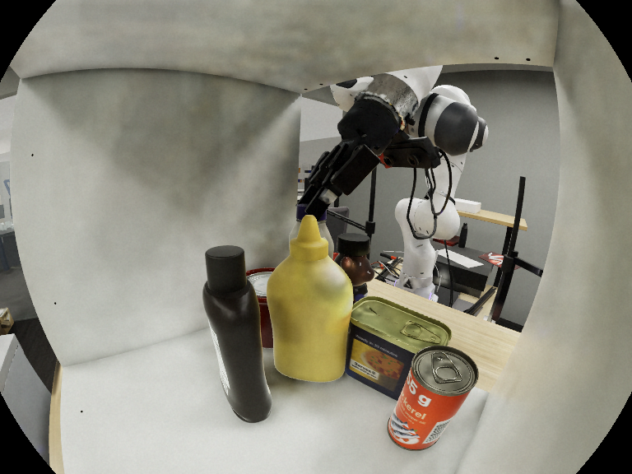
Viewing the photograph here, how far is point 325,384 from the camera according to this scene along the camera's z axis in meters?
0.22

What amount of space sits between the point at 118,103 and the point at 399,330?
1.198 ft

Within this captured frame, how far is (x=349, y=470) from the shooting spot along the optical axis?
4.98 inches

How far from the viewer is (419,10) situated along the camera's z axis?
0.10m

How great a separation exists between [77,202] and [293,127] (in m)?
0.30

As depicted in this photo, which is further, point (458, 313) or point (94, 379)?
point (458, 313)

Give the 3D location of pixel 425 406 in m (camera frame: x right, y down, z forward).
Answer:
(0.076, 0.116, 0.126)

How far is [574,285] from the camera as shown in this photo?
6.7 cm

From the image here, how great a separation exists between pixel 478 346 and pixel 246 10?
516 mm

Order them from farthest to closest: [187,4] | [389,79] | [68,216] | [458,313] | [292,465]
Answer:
[458,313] > [389,79] > [68,216] > [292,465] > [187,4]

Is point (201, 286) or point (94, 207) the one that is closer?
point (94, 207)

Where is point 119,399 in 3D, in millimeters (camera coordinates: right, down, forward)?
(-203, 168, 151)

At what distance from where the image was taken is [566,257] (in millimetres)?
89

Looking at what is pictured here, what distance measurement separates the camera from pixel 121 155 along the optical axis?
18.7 centimetres

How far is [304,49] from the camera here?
0.615 feet

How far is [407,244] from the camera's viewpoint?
0.76 meters

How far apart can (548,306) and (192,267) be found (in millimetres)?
353
